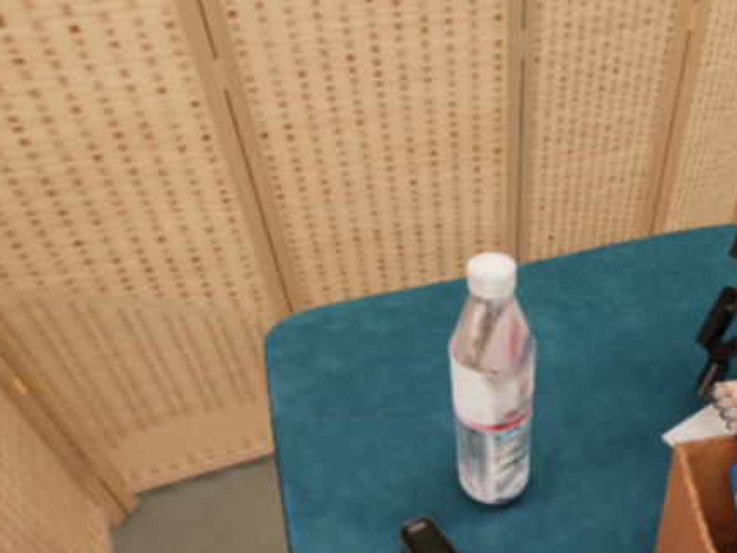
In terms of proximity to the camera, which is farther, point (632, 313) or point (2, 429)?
point (2, 429)

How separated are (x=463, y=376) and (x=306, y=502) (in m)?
0.210

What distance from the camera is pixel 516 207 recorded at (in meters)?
1.205

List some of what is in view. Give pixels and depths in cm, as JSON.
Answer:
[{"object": "clear water bottle", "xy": [481, 330], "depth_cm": 36.9}]

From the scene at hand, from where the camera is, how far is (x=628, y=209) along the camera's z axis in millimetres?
1326

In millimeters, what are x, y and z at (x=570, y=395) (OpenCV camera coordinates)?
(209, 122, 556)

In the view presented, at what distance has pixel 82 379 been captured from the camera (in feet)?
4.071

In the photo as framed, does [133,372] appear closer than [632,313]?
No

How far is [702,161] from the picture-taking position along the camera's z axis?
1.364m

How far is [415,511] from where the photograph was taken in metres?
0.474

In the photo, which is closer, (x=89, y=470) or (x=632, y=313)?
(x=632, y=313)

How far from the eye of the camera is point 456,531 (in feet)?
1.477

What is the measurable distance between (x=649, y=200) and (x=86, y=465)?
1399 mm

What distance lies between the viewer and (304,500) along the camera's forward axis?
0.504m

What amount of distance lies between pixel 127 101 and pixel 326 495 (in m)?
0.759

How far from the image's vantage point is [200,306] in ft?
4.015

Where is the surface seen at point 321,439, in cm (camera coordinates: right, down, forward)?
(-4.3, 16.1, 56.2)

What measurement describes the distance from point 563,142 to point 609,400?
0.766 m
